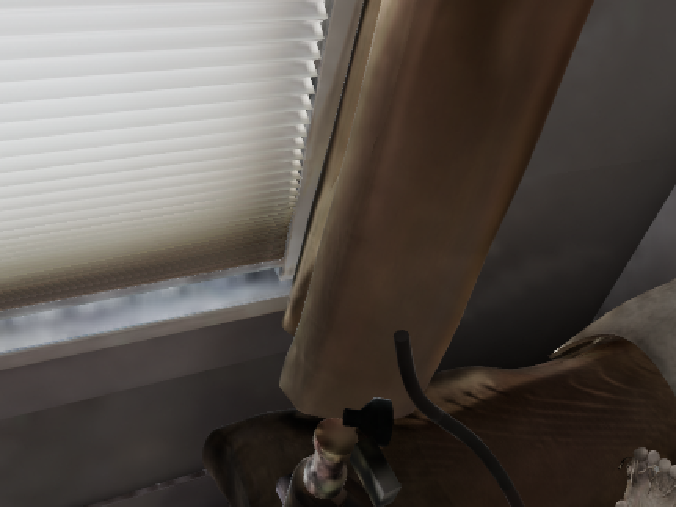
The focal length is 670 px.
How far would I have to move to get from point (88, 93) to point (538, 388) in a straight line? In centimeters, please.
65.5cm
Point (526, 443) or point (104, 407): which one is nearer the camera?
point (526, 443)
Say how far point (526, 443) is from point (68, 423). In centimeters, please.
65.6cm
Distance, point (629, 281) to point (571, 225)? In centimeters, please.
30.3cm
